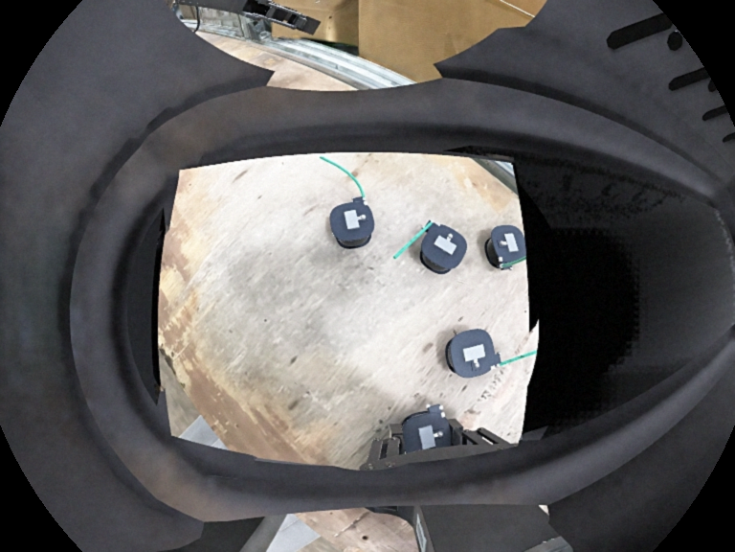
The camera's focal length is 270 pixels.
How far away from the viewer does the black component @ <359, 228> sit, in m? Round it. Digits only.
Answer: 0.21
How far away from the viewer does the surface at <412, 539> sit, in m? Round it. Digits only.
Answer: 0.15
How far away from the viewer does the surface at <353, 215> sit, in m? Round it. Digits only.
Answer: 0.21
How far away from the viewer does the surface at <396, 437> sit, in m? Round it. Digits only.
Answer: 0.15
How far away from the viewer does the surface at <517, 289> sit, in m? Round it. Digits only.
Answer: 0.22
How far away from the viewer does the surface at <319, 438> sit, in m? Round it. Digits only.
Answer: 0.18
